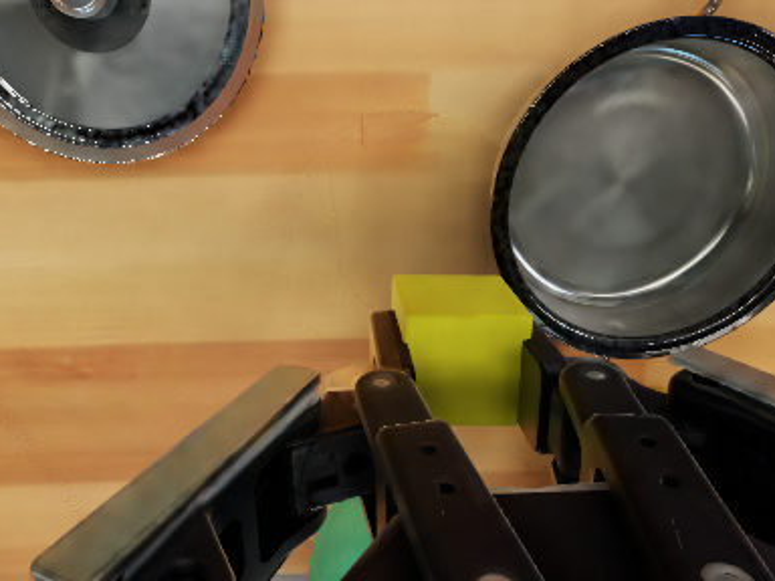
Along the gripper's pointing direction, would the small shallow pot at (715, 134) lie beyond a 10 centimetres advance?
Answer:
No.
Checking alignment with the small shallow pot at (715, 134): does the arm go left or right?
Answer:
right
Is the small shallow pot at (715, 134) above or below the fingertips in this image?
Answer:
Above.
